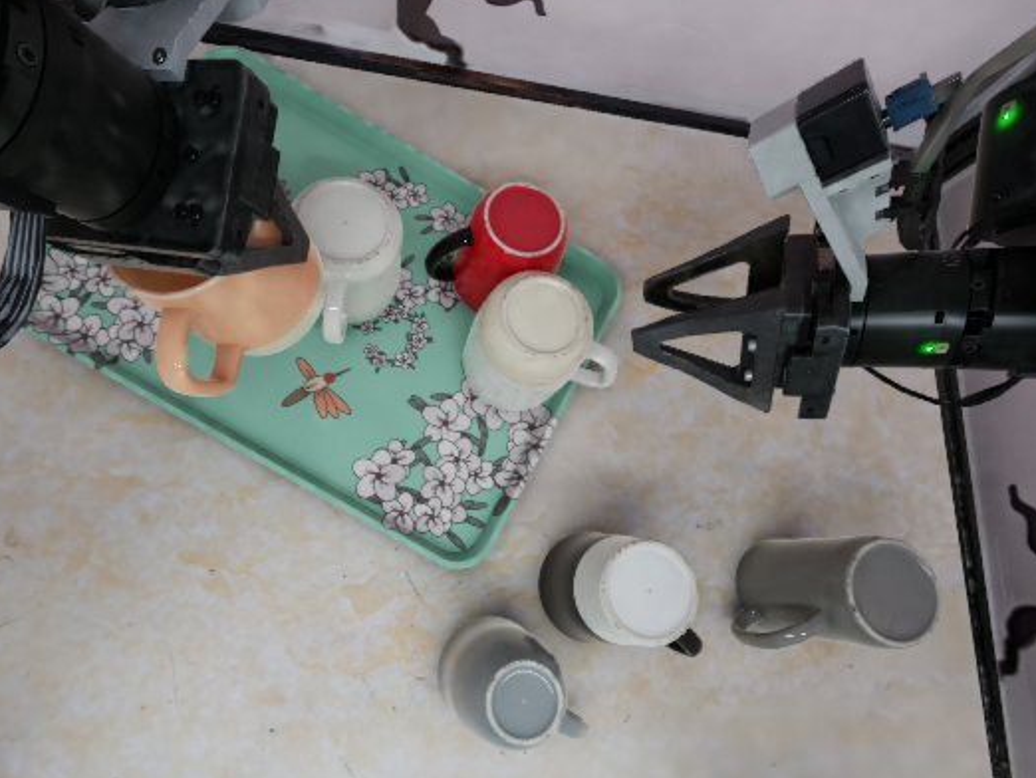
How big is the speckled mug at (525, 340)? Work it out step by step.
Real size ≈ 11.0 cm
Edge pixels: (462, 359), (593, 320)
Size in the image = sqrt((593 - 462)^2 + (359 - 320)^2) = 137 px
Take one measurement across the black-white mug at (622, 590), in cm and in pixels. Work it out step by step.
Real size ≈ 7.5 cm
Edge pixels: (616, 644), (630, 535)
Size in the image = sqrt((630 - 616)^2 + (644 - 535)^2) = 110 px
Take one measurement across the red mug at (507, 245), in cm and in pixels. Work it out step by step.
Real size ≈ 11.1 cm
Edge pixels: (458, 295), (555, 198)
Size in the image = sqrt((555 - 458)^2 + (295 - 198)^2) = 137 px
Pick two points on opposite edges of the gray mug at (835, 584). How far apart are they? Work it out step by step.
Real size ≈ 7.5 cm
Edge pixels: (835, 538), (835, 642)
Size in the image = 642 - 538 = 104 px
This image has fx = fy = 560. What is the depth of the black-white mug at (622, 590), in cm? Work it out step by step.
Distance = focal length * real size / size in the image = 560 * 7.5 / 110 = 38.2 cm
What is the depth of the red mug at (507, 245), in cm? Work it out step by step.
Distance = focal length * real size / size in the image = 560 * 11.1 / 137 = 45.4 cm
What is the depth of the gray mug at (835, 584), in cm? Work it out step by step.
Distance = focal length * real size / size in the image = 560 * 7.5 / 104 = 40.4 cm
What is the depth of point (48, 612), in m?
0.406
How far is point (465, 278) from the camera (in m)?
0.471
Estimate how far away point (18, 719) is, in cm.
39.0
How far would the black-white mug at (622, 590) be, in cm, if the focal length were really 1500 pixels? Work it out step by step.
Distance = focal length * real size / size in the image = 1500 * 7.5 / 110 = 102.3 cm
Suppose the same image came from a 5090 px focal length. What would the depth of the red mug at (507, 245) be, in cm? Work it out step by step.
Distance = focal length * real size / size in the image = 5090 * 11.1 / 137 = 412.4 cm
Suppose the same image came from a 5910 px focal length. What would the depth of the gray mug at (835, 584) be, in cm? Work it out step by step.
Distance = focal length * real size / size in the image = 5910 * 7.5 / 104 = 426.2 cm
